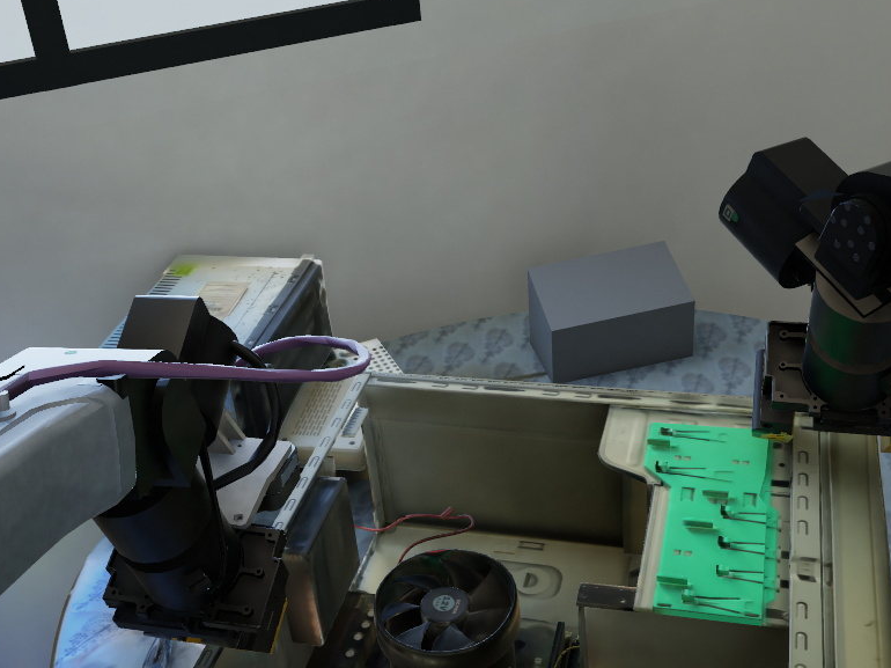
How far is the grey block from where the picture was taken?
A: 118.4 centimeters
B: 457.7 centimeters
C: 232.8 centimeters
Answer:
A
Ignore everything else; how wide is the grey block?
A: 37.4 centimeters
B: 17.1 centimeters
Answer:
B
